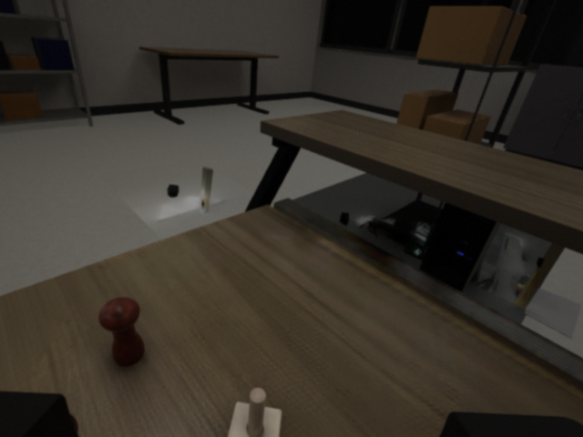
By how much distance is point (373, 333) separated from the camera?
301 mm

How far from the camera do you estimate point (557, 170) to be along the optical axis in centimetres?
35.1

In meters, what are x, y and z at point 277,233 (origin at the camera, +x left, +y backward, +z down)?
(0.021, -0.434, 0.021)

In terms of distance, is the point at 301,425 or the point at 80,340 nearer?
the point at 301,425

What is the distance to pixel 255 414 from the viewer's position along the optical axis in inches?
6.89

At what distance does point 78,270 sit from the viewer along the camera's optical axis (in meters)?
0.328

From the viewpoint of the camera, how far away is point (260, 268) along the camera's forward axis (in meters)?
0.366

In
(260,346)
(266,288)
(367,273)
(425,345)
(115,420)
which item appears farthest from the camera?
(367,273)

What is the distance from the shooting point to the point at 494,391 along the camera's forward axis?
0.265m

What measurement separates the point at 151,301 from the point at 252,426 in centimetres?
17.2

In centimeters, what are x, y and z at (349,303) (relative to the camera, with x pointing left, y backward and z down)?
(-5.9, -33.2, 8.9)

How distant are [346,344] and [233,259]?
16.0 cm

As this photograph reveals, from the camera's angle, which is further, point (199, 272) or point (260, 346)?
point (199, 272)

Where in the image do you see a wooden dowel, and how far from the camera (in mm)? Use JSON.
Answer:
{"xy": [257, 421], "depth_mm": 179}

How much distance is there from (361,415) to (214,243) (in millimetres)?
248

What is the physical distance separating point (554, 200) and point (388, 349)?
18.6cm

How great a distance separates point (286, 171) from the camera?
511 mm

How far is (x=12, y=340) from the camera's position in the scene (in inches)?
9.79
